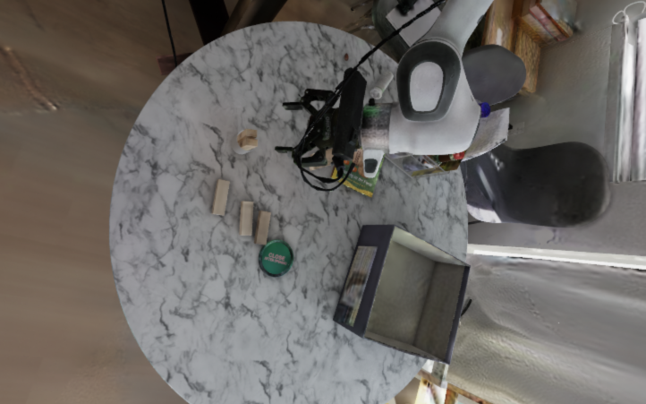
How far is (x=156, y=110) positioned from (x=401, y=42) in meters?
1.173

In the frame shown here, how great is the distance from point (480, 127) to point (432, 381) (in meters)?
1.042

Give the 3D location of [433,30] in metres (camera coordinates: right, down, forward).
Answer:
(0.184, -0.289, 0.551)

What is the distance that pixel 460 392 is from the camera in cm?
152.2

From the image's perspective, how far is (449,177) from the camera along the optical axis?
3.547ft

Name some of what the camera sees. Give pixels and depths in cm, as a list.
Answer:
- dark storage box (386, 266): 91.6 cm

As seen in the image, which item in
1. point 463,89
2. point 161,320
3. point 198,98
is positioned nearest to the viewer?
point 463,89

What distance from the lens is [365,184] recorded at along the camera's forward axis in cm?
87.5

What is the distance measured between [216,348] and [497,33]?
2.048 m

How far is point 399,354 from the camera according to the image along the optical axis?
0.930 meters

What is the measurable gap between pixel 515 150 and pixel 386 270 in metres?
1.293

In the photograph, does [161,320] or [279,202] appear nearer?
[161,320]

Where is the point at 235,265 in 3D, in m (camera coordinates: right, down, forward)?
(-0.193, 0.140, 0.693)

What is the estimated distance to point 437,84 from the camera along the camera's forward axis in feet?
1.532

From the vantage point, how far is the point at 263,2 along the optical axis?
0.991 m

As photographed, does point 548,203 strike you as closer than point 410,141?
No

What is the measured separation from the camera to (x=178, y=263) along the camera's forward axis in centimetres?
63.1

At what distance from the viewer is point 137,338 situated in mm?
586
